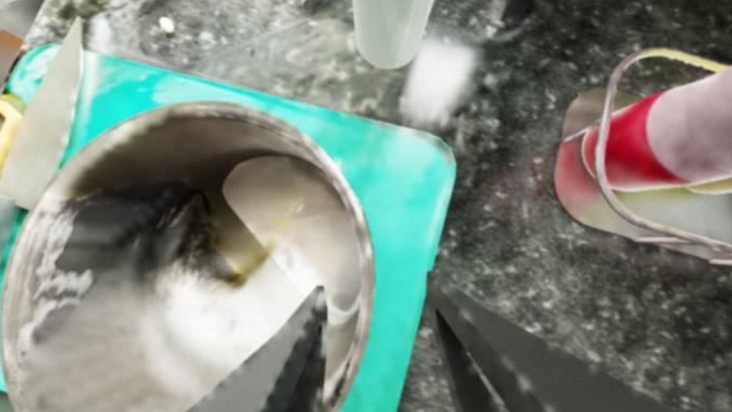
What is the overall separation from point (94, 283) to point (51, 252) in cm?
3.3

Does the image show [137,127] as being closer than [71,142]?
Yes

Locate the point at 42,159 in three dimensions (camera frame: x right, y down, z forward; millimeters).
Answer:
(-260, -37, 233)

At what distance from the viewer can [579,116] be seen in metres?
0.240

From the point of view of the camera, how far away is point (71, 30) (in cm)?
25.0

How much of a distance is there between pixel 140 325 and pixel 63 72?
22.5cm

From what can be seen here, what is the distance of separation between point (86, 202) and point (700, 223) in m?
0.471

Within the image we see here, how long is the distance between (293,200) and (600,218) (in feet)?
0.860

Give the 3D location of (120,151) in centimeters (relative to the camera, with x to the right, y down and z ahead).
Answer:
(-14.2, -3.2, 16.5)

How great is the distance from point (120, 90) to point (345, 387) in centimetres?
29.8

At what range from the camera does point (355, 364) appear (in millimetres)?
120

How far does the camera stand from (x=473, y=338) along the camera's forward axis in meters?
0.066

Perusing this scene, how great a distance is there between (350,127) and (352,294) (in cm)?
13.9

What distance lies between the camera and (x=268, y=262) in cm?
20.9

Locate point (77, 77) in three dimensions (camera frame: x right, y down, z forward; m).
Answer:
(-0.244, -0.109, 0.243)

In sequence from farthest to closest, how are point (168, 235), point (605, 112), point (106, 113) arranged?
point (106, 113)
point (168, 235)
point (605, 112)

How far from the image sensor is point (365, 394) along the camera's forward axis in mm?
215

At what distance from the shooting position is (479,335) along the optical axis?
62 millimetres

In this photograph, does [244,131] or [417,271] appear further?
[417,271]

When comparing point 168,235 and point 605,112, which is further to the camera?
point 168,235

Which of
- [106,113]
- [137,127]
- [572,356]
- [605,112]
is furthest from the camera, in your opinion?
[106,113]

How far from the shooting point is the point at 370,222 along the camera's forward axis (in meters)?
0.230

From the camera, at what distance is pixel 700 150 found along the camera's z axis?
148mm
